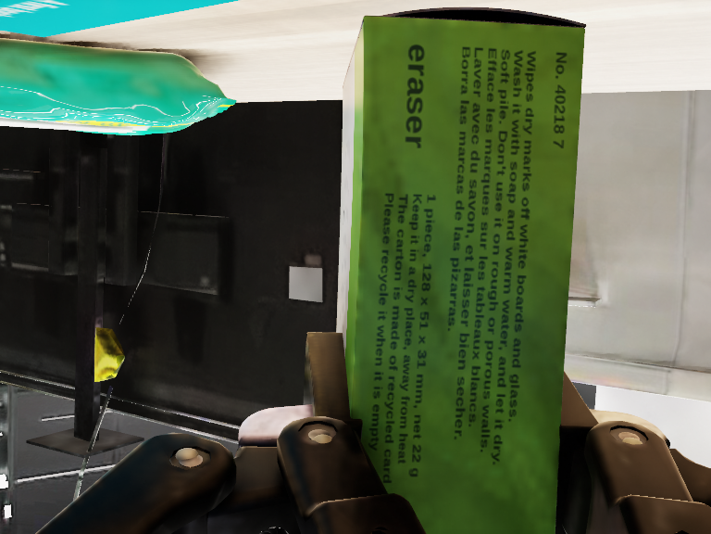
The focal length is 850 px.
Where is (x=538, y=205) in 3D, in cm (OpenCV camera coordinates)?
(2.9, -1.0, 13.5)

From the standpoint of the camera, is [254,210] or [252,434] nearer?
[252,434]

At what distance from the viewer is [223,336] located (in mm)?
2081

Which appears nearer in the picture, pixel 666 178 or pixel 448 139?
pixel 448 139

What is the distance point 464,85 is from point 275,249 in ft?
6.076

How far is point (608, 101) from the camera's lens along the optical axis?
55.09 inches

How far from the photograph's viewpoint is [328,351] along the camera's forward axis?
0.157 meters

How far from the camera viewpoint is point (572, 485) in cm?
13.5

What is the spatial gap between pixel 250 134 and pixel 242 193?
138 millimetres

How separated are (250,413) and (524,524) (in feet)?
6.414

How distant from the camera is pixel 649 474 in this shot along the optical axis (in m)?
0.117

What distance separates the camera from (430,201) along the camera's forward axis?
13.4 cm

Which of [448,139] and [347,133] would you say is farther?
[347,133]

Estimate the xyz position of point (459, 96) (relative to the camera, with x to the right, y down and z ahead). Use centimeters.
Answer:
(1.6, -2.7, 13.4)

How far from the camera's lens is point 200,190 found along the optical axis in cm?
209.6

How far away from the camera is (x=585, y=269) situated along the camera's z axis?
1435 mm

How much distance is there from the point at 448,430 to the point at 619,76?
1.489 ft
